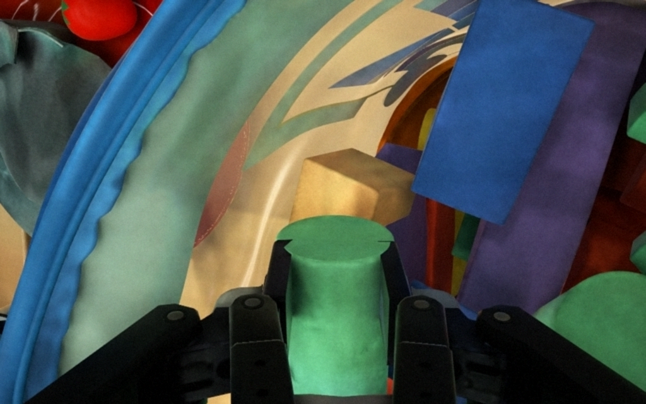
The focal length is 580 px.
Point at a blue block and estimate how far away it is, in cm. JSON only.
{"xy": [498, 99], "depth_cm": 19.5}
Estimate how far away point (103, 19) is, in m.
0.389
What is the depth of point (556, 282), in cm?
23.8
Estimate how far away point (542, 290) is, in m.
0.239
